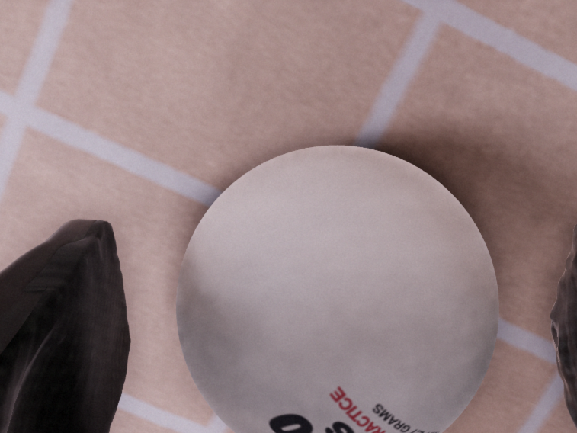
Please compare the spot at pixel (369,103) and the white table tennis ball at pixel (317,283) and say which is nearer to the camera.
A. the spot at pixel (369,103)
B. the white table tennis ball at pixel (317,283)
B

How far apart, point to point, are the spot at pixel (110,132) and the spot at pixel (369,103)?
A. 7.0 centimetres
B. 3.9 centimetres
B

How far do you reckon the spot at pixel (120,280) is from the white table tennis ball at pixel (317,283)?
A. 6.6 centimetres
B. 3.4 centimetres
B

